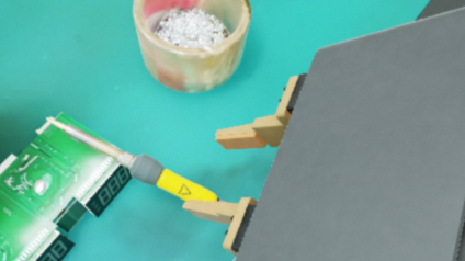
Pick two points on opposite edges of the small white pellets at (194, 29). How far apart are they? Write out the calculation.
Physical size ≈ 2.2 cm
Edge pixels: (179, 33), (205, 27)
Apparent size = √((205 − 179)² + (33 − 27)²) = 27 px
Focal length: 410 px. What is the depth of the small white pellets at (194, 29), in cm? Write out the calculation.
Depth = focal length × physical size / apparent size = 410 × 2.2 / 27 = 33.4 cm
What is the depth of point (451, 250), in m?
0.124
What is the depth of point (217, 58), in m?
0.319
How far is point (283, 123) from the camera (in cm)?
22.2
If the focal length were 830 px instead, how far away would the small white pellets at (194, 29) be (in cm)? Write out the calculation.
Depth = focal length × physical size / apparent size = 830 × 2.2 / 27 = 67.6 cm
